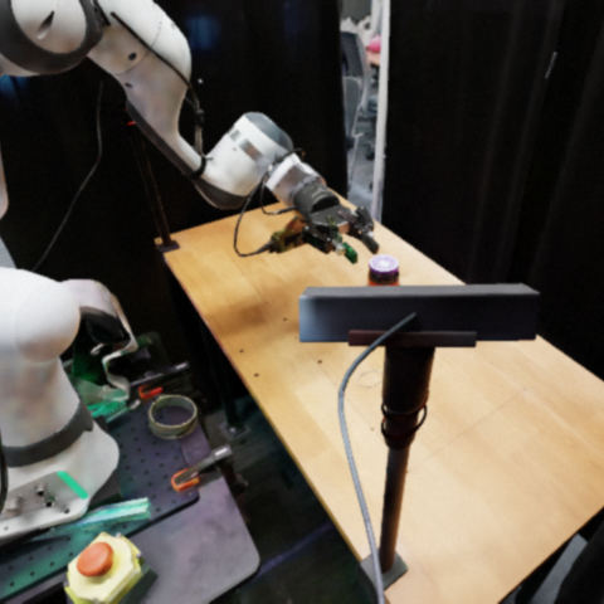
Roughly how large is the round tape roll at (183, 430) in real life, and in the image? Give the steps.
Real size ≈ 8.8 cm
Edge pixels: (148, 416), (197, 416)
Size in the image = 197 − 148 = 49 px
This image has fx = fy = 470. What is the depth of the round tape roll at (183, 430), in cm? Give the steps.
Distance = focal length × real size ÷ size in the image = 470 × 8.8 ÷ 49 = 84.4 cm
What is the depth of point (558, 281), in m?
1.29
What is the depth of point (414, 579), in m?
0.66
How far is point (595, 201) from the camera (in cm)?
111.1
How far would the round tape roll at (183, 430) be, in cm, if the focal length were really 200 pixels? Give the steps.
Distance = focal length × real size ÷ size in the image = 200 × 8.8 ÷ 49 = 35.9 cm
